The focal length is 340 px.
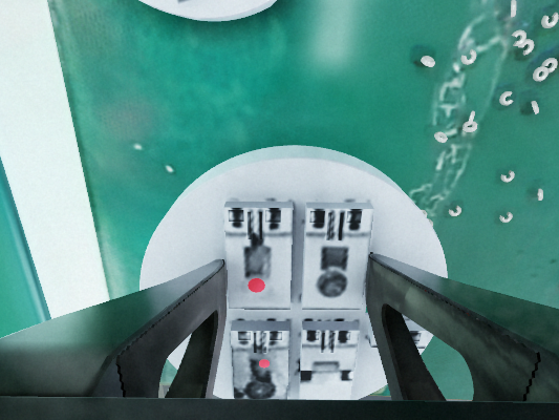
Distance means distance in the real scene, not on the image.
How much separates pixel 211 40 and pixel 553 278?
224 millimetres

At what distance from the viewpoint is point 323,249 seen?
0.104 meters

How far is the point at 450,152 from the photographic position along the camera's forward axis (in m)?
0.165

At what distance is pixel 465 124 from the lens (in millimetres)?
156

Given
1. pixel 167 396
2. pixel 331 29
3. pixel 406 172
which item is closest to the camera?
pixel 167 396

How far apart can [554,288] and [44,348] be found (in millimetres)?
250

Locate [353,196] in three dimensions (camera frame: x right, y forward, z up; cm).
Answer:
(2.2, 10.3, 0.4)

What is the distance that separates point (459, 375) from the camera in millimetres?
235

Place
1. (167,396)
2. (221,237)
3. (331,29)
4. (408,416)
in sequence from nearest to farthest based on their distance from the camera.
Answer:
(408,416)
(167,396)
(221,237)
(331,29)

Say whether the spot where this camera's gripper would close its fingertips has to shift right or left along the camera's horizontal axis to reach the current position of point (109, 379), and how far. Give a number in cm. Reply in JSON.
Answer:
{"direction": "left", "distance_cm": 2.5}

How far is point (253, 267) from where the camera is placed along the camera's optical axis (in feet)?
0.350

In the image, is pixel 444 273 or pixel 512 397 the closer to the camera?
pixel 512 397

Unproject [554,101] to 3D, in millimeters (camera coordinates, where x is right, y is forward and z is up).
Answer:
(124, 154, 49)

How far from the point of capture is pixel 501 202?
17.6 cm

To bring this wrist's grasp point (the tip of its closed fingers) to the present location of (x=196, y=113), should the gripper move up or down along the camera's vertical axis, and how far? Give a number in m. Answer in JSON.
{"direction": "up", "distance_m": 0.065}

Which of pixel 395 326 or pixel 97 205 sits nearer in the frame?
pixel 395 326

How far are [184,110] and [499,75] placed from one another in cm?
14.1

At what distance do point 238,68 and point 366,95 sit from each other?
58 mm

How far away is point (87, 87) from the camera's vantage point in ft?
0.505

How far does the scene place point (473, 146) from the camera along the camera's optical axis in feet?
0.537

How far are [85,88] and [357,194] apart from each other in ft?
0.430

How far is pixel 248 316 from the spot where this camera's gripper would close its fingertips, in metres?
0.025

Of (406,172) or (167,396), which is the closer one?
(167,396)

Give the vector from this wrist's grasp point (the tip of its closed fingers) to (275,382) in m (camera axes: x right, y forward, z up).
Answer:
(-0.007, 0.014, -0.042)

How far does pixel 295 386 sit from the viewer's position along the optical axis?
133mm

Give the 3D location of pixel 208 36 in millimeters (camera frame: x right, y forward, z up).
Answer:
(-30, 144, 73)

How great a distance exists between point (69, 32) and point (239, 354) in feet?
0.482
